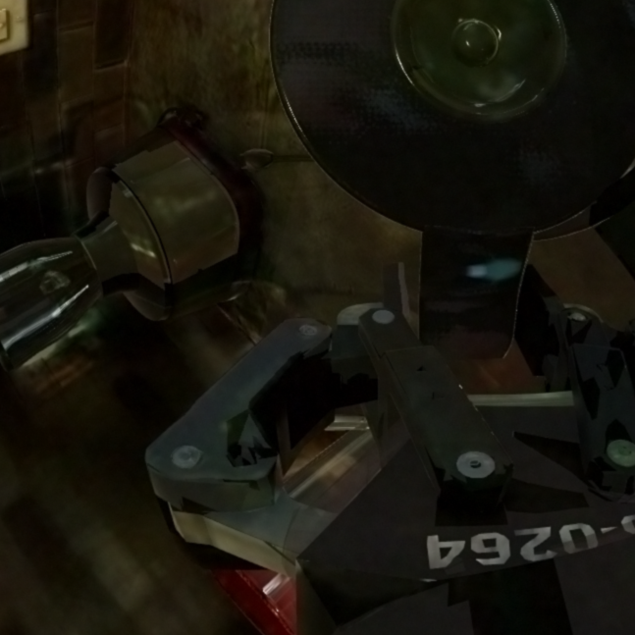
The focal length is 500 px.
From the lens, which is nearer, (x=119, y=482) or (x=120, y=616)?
(x=120, y=616)

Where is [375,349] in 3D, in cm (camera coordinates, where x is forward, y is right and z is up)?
(11.0, 1.3, -0.7)

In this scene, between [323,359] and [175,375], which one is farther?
[175,375]

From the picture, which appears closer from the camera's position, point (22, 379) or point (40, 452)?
point (40, 452)

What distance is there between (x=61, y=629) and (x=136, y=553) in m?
0.120

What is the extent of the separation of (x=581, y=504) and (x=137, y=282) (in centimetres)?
48.6

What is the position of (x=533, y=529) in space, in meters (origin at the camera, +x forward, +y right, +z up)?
(0.065, 0.031, -0.032)

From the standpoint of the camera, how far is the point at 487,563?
61mm

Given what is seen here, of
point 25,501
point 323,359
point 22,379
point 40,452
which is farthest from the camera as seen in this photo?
point 22,379

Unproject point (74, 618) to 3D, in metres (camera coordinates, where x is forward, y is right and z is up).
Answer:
(0.405, -0.251, -0.300)

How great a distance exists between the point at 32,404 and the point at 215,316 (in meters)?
0.266

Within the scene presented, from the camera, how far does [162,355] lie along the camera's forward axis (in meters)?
0.613

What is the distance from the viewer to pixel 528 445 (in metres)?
0.082

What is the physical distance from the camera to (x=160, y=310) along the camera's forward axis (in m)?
0.508

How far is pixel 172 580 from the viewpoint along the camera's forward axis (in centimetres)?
45.7

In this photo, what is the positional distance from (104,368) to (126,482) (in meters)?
0.147

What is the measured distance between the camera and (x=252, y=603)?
0.413 meters

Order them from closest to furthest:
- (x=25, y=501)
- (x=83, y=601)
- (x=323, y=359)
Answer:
(x=323, y=359), (x=83, y=601), (x=25, y=501)

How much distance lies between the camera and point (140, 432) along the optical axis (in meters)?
0.547

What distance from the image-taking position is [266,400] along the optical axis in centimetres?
10.0

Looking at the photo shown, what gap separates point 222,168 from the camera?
1.583 ft

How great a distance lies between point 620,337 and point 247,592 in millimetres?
412

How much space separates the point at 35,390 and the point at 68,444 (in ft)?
0.270
